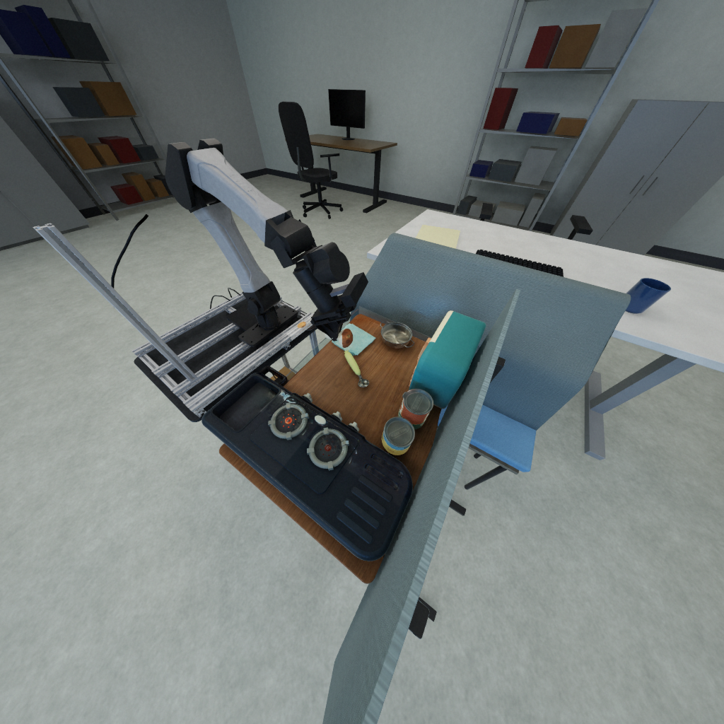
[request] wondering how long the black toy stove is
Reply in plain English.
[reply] 473 millimetres end to end.
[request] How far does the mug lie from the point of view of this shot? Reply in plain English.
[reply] Maybe 759 millimetres.
